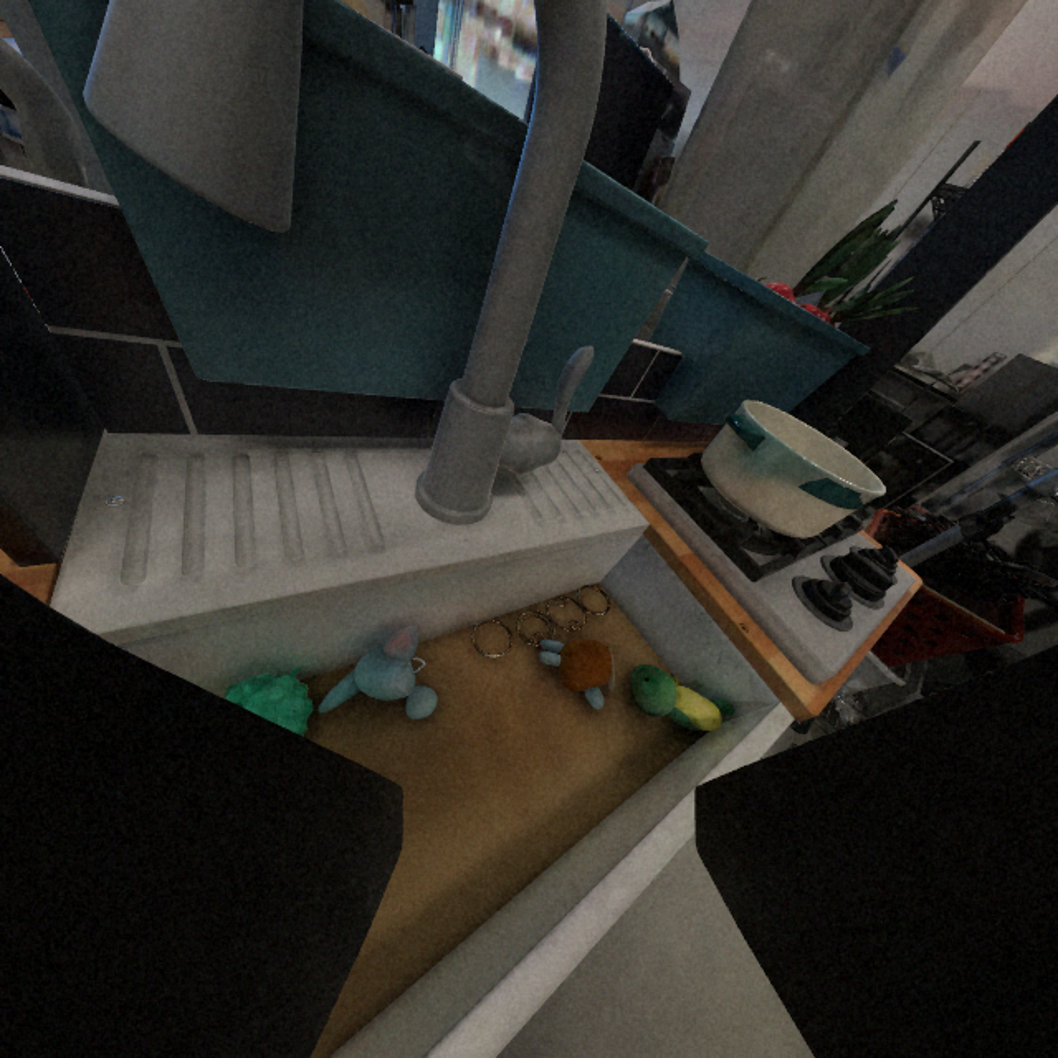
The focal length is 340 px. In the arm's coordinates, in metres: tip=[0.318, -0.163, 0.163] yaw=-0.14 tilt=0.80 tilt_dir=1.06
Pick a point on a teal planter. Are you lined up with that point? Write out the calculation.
Teal planter: pixel (731, 349)
Spot straight below the gripper: (425, 843)
Offset right in the picture ≈ 0.163 m
Offset up in the picture ≈ 0.300 m
Picture right, in the arm's axes = (cos(yaw), sin(yaw)) = (cos(-0.14), sin(-0.14)) = (0.990, -0.140)
Picture up, in the arm's axes = (-sin(yaw), cos(yaw)) = (0.140, 0.990)
Move = offset right × picture right + offset up × picture up = 0.163 × (0.990, -0.140) + 0.300 × (0.140, 0.990) = (0.203, 0.274) m
New position = tip + move = (0.318, -0.163) + (0.203, 0.274) = (0.521, 0.111) m
Distance to move = √(0.203² + 0.274²) = 0.341 m
Lined up (within 0.02 m)? 0.341 ≥ 0.02, so no
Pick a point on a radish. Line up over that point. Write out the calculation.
Radish: pixel (825, 262)
Spot straight below the gripper: (425, 843)
Offset right in the picture ≈ 0.219 m
Offset up in the picture ≈ 0.352 m
Picture right, in the arm's axes = (cos(yaw), sin(yaw)) = (cos(-0.14), sin(-0.14)) = (0.990, -0.140)
Picture up, in the arm's axes = (-sin(yaw), cos(yaw)) = (0.140, 0.990)
Move = offset right × picture right + offset up × picture up = 0.219 × (0.990, -0.140) + 0.352 × (0.140, 0.990) = (0.266, 0.318) m
New position = tip + move = (0.318, -0.163) + (0.266, 0.318) = (0.584, 0.155) m
Distance to move = √(0.266² + 0.318²) = 0.415 m
Lined up to begin with (within 0.02 m)? 0.415 ≥ 0.02, so no
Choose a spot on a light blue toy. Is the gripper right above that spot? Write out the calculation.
Light blue toy: pixel (395, 671)
Spot straight below the gripper: (425, 843)
Offset right in the picture ≈ -0.036 m
Offset up in the picture ≈ 0.078 m
Picture right, in the arm's axes = (cos(yaw), sin(yaw)) = (cos(-0.14), sin(-0.14)) = (0.990, -0.140)
Picture up, in the arm's axes = (-sin(yaw), cos(yaw)) = (0.140, 0.990)
Move = offset right × picture right + offset up × picture up = -0.036 × (0.990, -0.140) + 0.078 × (0.140, 0.990) = (-0.025, 0.082) m
New position = tip + move = (0.318, -0.163) + (-0.025, 0.082) = (0.293, -0.081) m
Distance to move = √((-0.025)² + 0.082²) = 0.086 m
Lined up (within 0.02 m)? 0.086 ≥ 0.02, so no
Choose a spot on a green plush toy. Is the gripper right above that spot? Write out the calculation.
Green plush toy: pixel (652, 696)
Spot straight below the gripper: (425, 843)
Offset right in the picture ≈ 0.142 m
Offset up in the picture ≈ 0.078 m
Picture right, in the arm's axes = (cos(yaw), sin(yaw)) = (cos(-0.14), sin(-0.14)) = (0.990, -0.140)
Picture up, in the arm's axes = (-sin(yaw), cos(yaw)) = (0.140, 0.990)
Move = offset right × picture right + offset up × picture up = 0.142 × (0.990, -0.140) + 0.078 × (0.140, 0.990) = (0.151, 0.057) m
New position = tip + move = (0.318, -0.163) + (0.151, 0.057) = (0.469, -0.106) m
Distance to move = √(0.151² + 0.057²) = 0.161 m
Lined up (within 0.02 m)? 0.161 ≥ 0.02, so no
